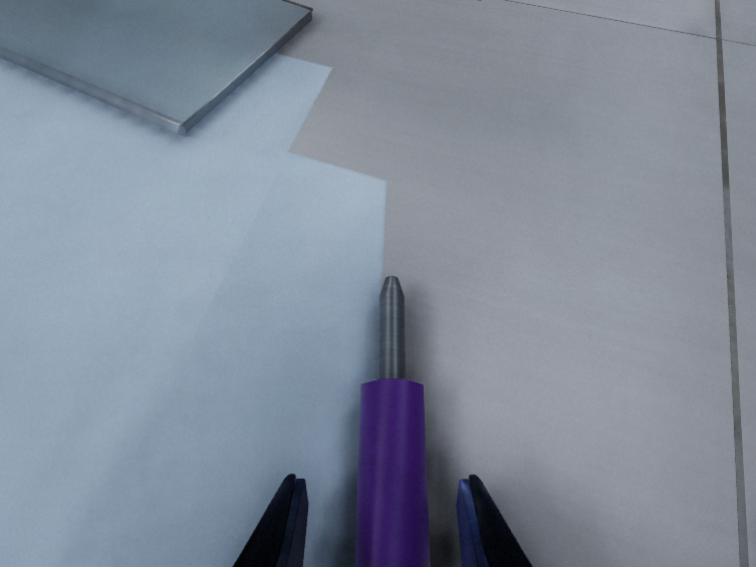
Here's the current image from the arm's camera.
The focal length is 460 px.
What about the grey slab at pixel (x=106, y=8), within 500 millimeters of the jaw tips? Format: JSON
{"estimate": true}
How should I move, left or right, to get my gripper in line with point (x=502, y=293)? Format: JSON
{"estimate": "right"}
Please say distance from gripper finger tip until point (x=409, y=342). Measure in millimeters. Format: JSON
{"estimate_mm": 40}
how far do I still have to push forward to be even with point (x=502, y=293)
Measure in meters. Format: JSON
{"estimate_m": 0.051}
